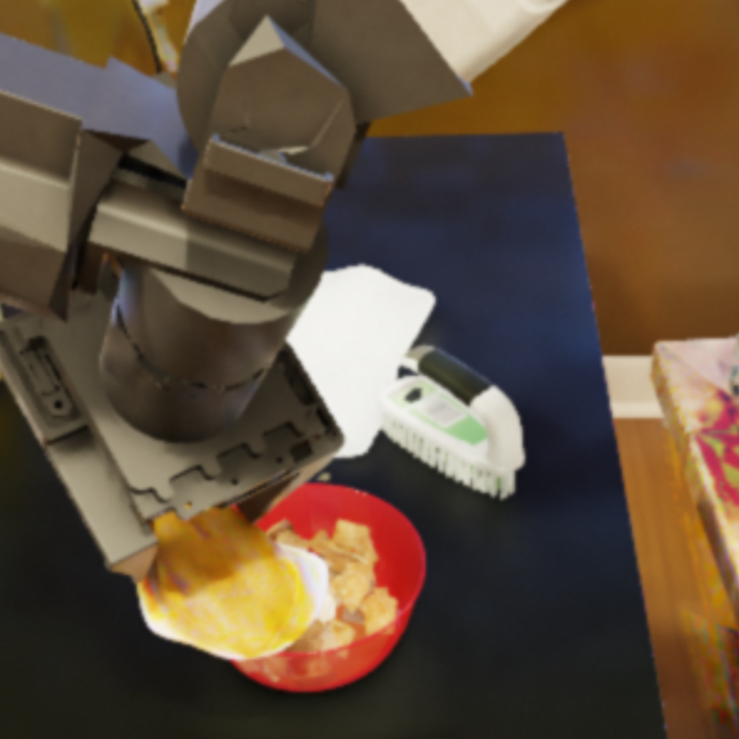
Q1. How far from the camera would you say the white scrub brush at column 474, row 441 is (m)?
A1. Approx. 0.69 metres

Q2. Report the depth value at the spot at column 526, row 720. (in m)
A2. Approx. 0.56 metres

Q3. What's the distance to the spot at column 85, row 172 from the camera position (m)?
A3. Approx. 0.33 metres

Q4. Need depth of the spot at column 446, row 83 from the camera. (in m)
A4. Approx. 0.30 metres

